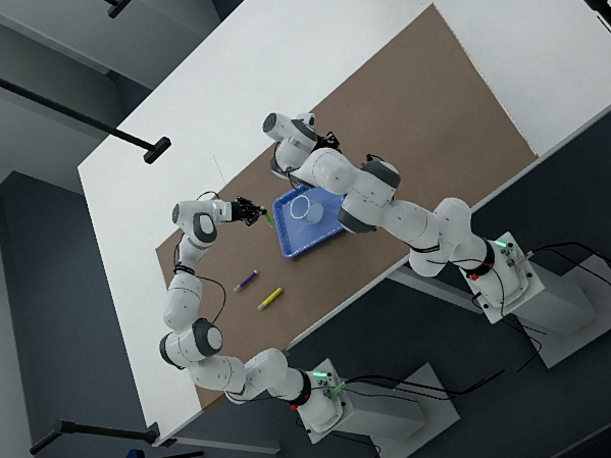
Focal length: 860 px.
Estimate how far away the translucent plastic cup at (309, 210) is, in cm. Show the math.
Actual size ≈ 12.5 cm
Opposite edges: (291, 204), (323, 215)
Size in pixels = √((323 - 291)² + (215 - 204)²) = 34 px
Distance from the camera = focal length · actual size / size in pixels = 860 · 12.5 / 34 = 316.2 cm
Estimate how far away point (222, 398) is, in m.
3.323
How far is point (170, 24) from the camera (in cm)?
464.8
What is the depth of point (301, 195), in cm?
333.6
